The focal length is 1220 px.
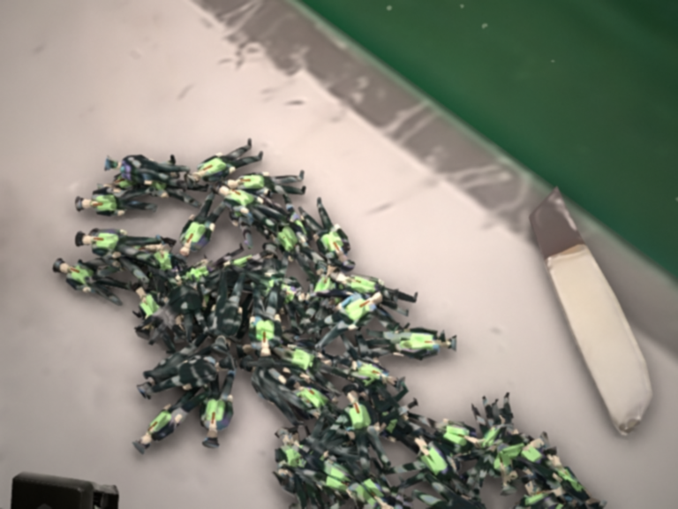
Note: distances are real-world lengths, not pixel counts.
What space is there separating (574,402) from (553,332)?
0.099ft

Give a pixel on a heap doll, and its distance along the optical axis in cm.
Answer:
[94, 262], 50.5 cm

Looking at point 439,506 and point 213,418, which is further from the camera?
point 213,418

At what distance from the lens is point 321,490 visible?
447mm

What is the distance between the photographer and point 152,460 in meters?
0.47

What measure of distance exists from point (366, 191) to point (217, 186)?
63 mm

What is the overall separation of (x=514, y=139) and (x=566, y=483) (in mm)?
164

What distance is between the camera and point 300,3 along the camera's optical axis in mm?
578

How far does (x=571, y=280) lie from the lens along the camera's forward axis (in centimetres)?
47.8

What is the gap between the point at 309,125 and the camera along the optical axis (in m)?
0.54

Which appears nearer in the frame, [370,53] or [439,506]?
[439,506]

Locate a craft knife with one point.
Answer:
(593, 334)

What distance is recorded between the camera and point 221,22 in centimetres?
57.7

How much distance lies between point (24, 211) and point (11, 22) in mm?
112

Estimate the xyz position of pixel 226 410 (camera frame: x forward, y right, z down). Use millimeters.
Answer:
(469, -43, 60)

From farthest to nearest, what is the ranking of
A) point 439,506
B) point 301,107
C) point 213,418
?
point 301,107, point 213,418, point 439,506

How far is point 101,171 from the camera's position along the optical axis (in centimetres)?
54.0

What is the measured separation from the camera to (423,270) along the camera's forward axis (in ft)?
1.63

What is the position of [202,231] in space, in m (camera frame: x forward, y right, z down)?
(0.509, -0.057, -0.009)
